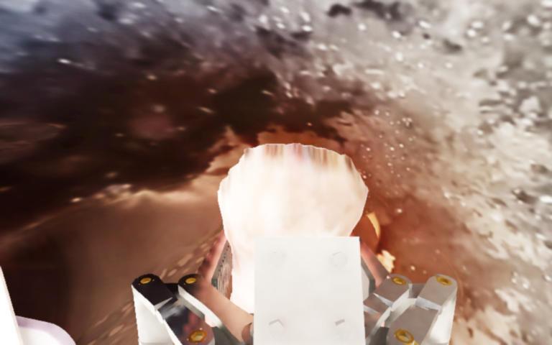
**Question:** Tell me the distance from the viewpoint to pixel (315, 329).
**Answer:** 6.8cm

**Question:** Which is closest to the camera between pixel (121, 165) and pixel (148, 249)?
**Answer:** pixel (121, 165)

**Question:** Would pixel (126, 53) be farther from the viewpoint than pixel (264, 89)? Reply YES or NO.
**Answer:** NO

